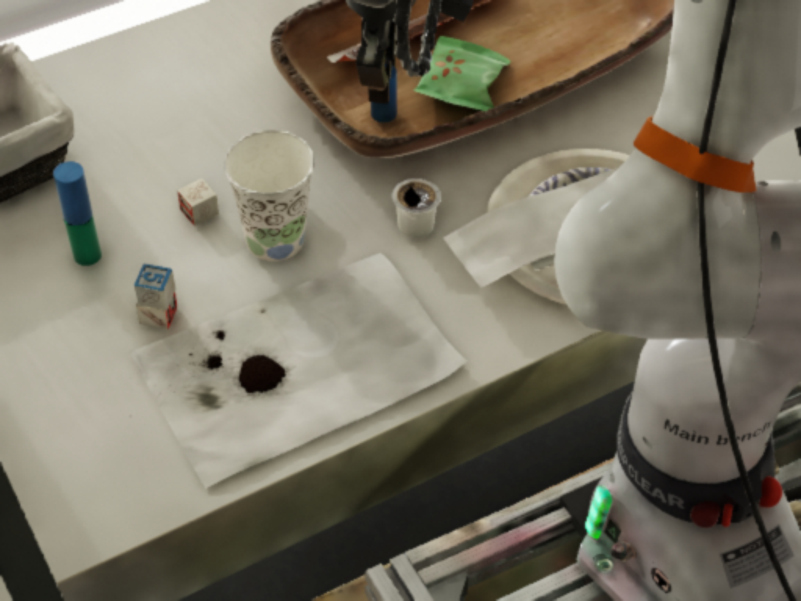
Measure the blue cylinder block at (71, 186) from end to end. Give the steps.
Actual span ≈ 6.4 cm
Edge pixels: (66, 161), (80, 223)
Span in the image = sqrt((80 - 66)^2 + (223 - 161)^2) = 64 px
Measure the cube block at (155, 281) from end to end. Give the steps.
Actual span ≈ 4.2 cm
Edge pixels: (150, 308), (159, 266)
Span in the image = sqrt((159 - 150)^2 + (308 - 266)^2) = 43 px
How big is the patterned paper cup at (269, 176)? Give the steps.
Actual span ≈ 13.4 cm
Edge pixels: (269, 130), (269, 261)
Span in the image = 261 - 130 = 131 px
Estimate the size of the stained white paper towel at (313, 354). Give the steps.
Actual span ≈ 27.3 cm
Edge pixels: (167, 420), (420, 306)
Span in the image = sqrt((420 - 167)^2 + (420 - 306)^2) = 277 px
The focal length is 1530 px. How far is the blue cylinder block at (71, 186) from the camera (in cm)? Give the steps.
Depth = focal length * actual span / span in the image = 1530 * 6.4 / 64 = 153.0 cm
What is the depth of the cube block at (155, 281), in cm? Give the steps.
Depth = focal length * actual span / span in the image = 1530 * 4.2 / 43 = 149.4 cm
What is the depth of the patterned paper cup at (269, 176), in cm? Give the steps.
Depth = focal length * actual span / span in the image = 1530 * 13.4 / 131 = 156.5 cm
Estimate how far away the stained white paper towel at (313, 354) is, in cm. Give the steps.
Depth = focal length * actual span / span in the image = 1530 * 27.3 / 277 = 150.8 cm
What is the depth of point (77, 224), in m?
1.513
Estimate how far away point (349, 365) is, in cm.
147.9
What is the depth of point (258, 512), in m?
1.415
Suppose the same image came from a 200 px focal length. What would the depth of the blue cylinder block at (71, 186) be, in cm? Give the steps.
Depth = focal length * actual span / span in the image = 200 * 6.4 / 64 = 20.0 cm
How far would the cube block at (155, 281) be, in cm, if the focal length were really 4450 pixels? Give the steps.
Depth = focal length * actual span / span in the image = 4450 * 4.2 / 43 = 434.7 cm
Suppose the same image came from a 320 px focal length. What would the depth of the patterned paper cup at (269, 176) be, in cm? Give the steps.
Depth = focal length * actual span / span in the image = 320 * 13.4 / 131 = 32.7 cm
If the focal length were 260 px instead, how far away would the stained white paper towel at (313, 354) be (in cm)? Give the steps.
Depth = focal length * actual span / span in the image = 260 * 27.3 / 277 = 25.6 cm
